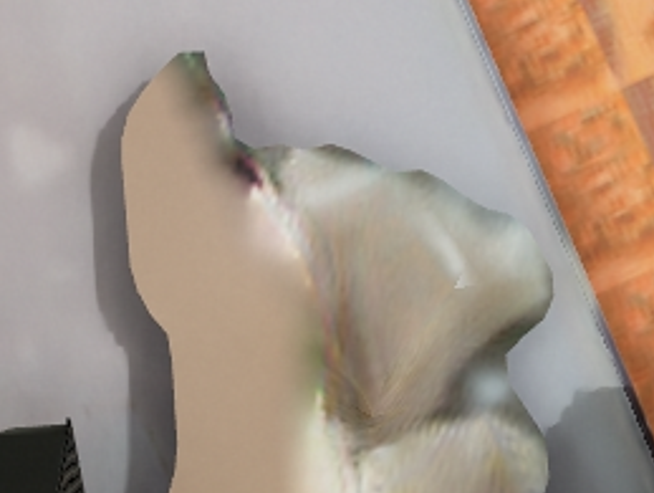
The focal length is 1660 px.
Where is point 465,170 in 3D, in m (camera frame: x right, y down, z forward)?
(0.016, -0.008, 0.185)

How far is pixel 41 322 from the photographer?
0.188m

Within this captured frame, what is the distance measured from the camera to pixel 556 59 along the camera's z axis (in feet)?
0.634

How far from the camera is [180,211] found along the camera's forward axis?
0.179 m

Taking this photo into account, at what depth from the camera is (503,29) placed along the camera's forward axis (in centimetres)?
19.3

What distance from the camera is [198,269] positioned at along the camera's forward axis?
0.179 meters

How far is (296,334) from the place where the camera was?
177mm

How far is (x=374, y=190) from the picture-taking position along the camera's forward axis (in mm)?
183

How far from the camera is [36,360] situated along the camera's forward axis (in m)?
0.188

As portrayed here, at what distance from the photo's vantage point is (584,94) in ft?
0.635
